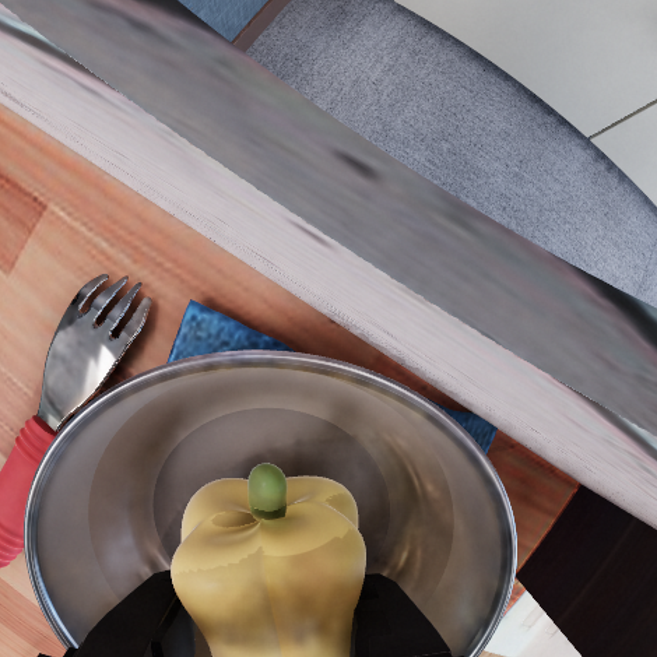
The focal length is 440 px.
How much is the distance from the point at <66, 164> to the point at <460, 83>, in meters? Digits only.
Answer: 0.776
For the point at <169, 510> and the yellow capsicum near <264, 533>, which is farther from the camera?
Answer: point at <169, 510>
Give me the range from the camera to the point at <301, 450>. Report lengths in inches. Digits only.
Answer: 5.0
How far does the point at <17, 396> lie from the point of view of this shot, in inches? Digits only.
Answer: 5.0
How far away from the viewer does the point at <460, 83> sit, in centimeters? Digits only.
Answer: 69.9
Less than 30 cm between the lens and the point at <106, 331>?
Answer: Yes
